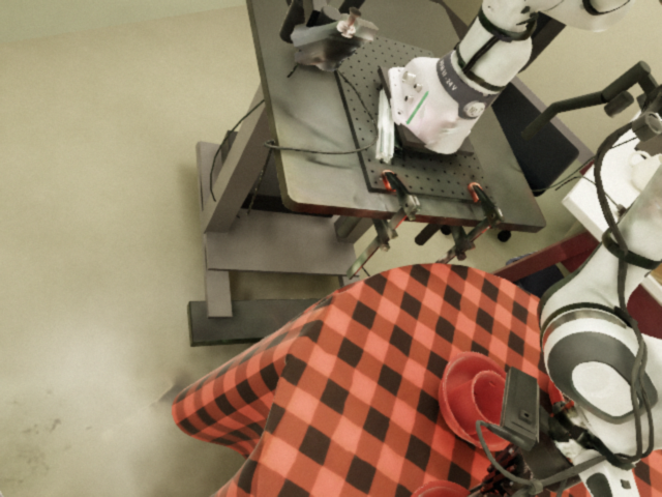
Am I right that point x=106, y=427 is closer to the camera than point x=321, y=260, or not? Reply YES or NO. YES
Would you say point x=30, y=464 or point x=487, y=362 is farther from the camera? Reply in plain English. I think point x=30, y=464.
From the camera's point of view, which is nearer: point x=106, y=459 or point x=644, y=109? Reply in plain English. Point x=644, y=109 is closer.
